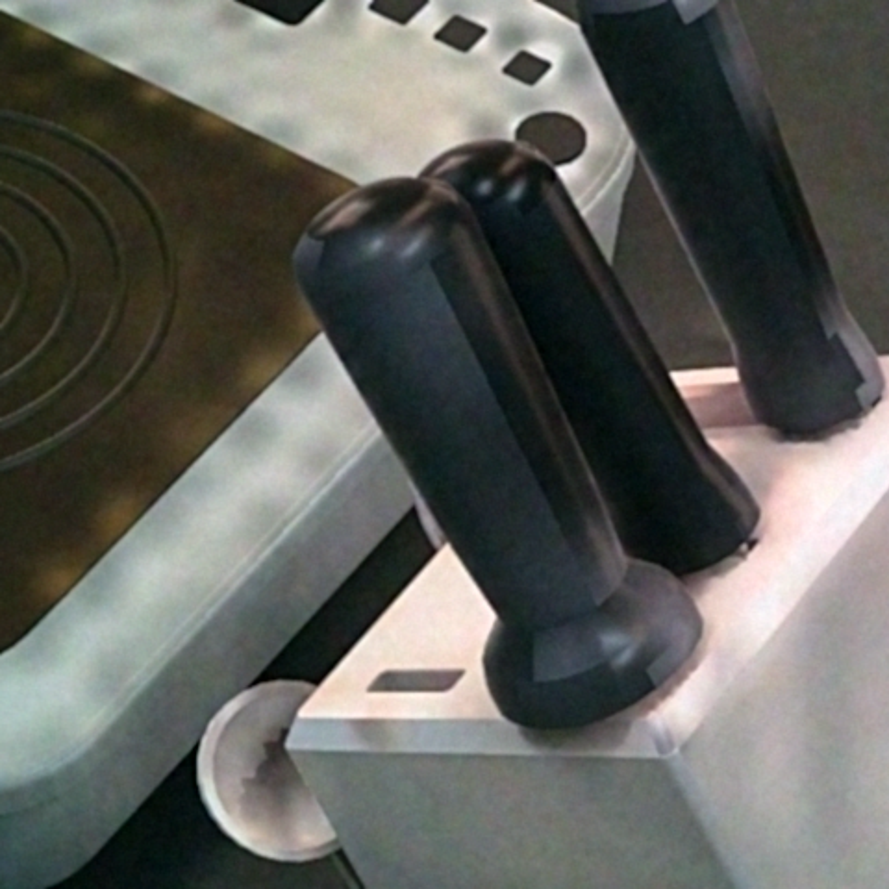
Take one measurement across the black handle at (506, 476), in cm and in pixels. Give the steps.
Real size ≈ 6.3 cm
Endpoints: (361, 186), (623, 710)
Size in the image = √((623 − 361)² + (710 − 186)²) = 586 px
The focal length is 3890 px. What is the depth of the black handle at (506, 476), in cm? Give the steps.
Depth = focal length × real size / size in the image = 3890 × 6.3 / 586 = 41.8 cm
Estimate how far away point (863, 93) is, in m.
0.683
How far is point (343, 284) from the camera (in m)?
0.395
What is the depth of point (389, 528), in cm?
60.9
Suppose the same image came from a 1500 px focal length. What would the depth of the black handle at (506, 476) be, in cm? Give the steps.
Depth = focal length × real size / size in the image = 1500 × 6.3 / 586 = 16.1 cm
